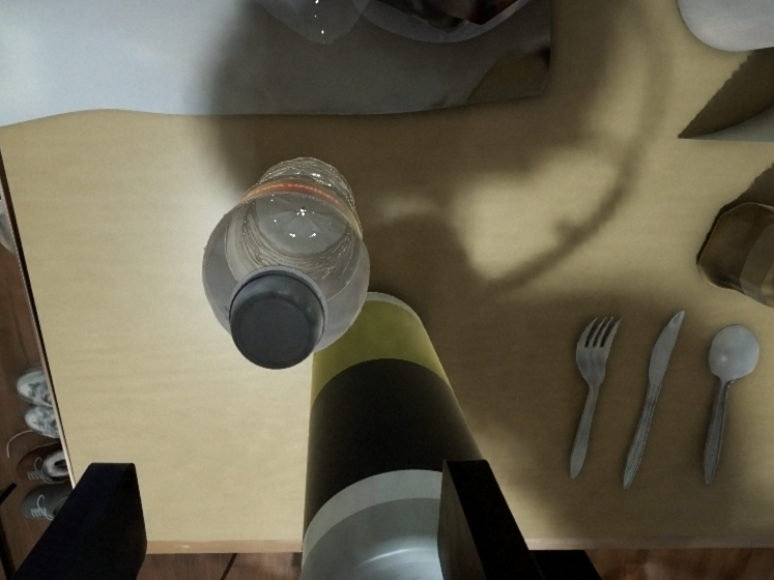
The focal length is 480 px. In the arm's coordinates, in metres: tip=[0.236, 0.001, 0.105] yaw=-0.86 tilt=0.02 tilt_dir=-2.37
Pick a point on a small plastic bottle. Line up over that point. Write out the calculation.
Small plastic bottle: at (326, 235)
Spot straight below the gripper: (306, 357)
Gap right in the picture ~ 0.006 m
Gap up in the picture ~ 0.029 m
Picture right, in the arm's axes = (cos(yaw), sin(yaw)) = (cos(-0.86), sin(-0.86)) = (0.652, -0.758)
Picture up, in the arm's axes = (-sin(yaw), cos(yaw)) = (0.758, 0.652)
Move = gap right * picture right + gap up * picture up = 0.006 * (0.652, -0.758) + 0.029 * (0.758, 0.652) = (0.026, 0.014) m
Target = tip + move = (0.236, 0.001) + (0.026, 0.014) = (0.262, 0.015) m
Length of the move = sqrt(0.026**2 + 0.014**2) = 0.030 m
Lined up before the move (within 0.02 m)? 0.030 >= 0.02, so no
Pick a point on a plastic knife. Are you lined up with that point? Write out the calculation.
Plastic knife: at (637, 444)
Spot straight below the gripper: (306, 357)
Gap right in the picture ~ 0.260 m
Gap up in the picture ~ -0.188 m
Picture right, in the arm's axes = (cos(yaw), sin(yaw)) = (cos(-0.86), sin(-0.86)) = (0.652, -0.758)
Picture up, in the arm's axes = (-sin(yaw), cos(yaw)) = (0.758, 0.652)
Move = gap right * picture right + gap up * picture up = 0.260 * (0.652, -0.758) + (-0.188) * (0.758, 0.652) = (0.027, -0.320) m
Target = tip + move = (0.236, 0.001) + (0.027, -0.320) = (0.263, -0.319) m
Length of the move = sqrt(0.027**2 + (-0.320)**2) = 0.321 m
Lined up (within 0.02 m)? 0.321 >= 0.02, so no
